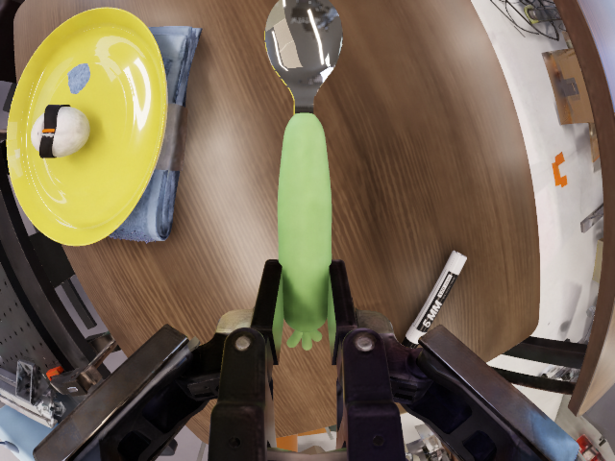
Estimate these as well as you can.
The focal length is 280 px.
Looking through the camera, point (366, 341) is about 0.073 metres away.
The yellow plate located at (107, 172) and point (614, 212) differ in depth, and the closer of them is point (614, 212).
The distance from the camera to the spoon located at (293, 29) is 0.096 metres.
Relative to the camera, point (155, 424) sits at a depth of 0.064 metres.
